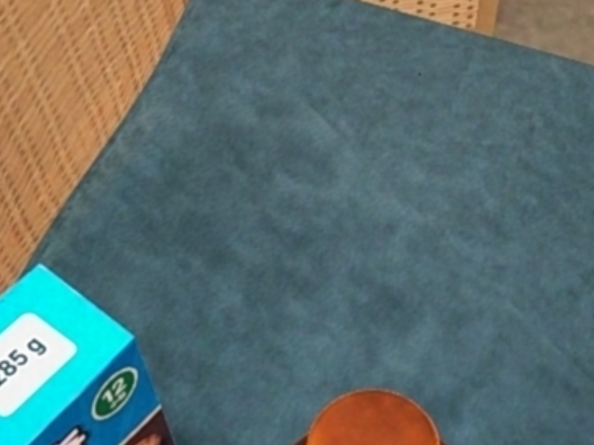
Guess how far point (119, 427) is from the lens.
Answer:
42.9 cm
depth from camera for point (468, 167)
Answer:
62.8 cm
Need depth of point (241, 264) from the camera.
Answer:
59.1 cm
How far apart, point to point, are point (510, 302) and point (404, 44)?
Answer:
21.9 cm
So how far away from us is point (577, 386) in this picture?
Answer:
53.1 cm
